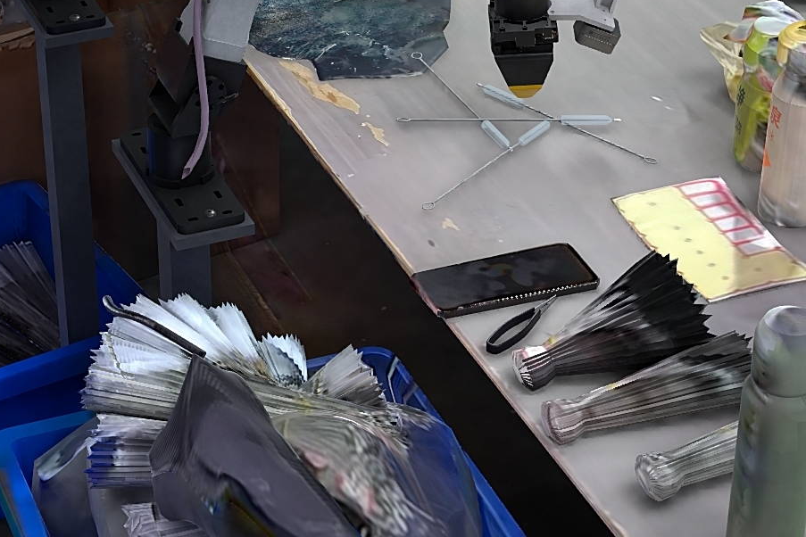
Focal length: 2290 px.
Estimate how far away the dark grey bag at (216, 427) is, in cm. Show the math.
Actual size ≈ 11.6 cm
Edges: (151, 476), (257, 397)
Size in the image = √((257 − 151)² + (476 − 397)²) = 132 px
Depth = focal length × actual size ÷ size in the image = 2290 × 11.6 ÷ 132 = 201.2 cm
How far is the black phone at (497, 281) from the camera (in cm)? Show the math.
Actual size ≈ 16.7 cm
Edges: (420, 297), (587, 263)
Size in the image = √((587 − 420)² + (297 − 263)²) = 170 px
Depth = focal length × actual size ÷ size in the image = 2290 × 16.7 ÷ 170 = 225.0 cm
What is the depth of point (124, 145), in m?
2.334
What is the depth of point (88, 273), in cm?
283.6
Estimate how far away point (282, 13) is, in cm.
263.6
